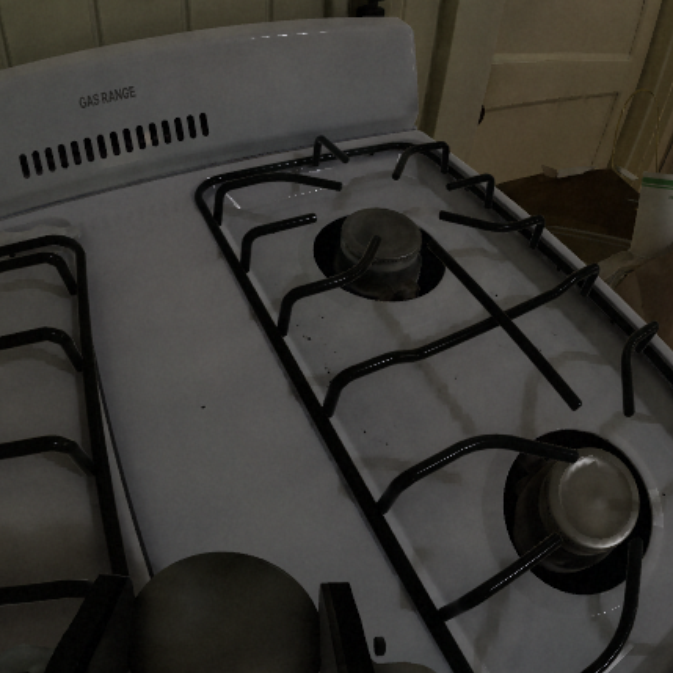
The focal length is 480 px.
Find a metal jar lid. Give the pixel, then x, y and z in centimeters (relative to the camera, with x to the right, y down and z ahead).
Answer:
(198, 623), at (-2.8, 6.6, 9.3)

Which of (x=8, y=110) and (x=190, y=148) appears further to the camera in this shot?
(x=190, y=148)

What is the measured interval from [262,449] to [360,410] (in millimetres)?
70

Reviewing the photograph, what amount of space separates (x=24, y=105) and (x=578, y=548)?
1.520 ft

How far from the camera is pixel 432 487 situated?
0.814ft

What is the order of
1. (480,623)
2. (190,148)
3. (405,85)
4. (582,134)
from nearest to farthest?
1. (480,623)
2. (190,148)
3. (405,85)
4. (582,134)

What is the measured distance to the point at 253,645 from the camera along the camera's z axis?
3.63 inches

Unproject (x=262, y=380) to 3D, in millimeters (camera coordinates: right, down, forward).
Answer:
(-38, 23, 250)

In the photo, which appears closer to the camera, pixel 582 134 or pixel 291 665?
pixel 291 665

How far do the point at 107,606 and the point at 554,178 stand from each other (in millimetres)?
656

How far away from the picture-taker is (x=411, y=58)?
42.3cm

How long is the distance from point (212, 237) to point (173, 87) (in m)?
0.136

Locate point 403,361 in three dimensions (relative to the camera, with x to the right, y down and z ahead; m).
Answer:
(0.033, 0.013, 0.238)

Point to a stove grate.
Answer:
(444, 637)

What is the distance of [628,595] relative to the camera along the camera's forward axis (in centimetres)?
16.2

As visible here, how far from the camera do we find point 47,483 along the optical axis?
0.179 m

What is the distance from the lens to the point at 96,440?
0.187m

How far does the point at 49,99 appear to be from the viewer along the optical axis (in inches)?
11.34

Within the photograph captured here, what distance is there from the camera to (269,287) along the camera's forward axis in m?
0.330
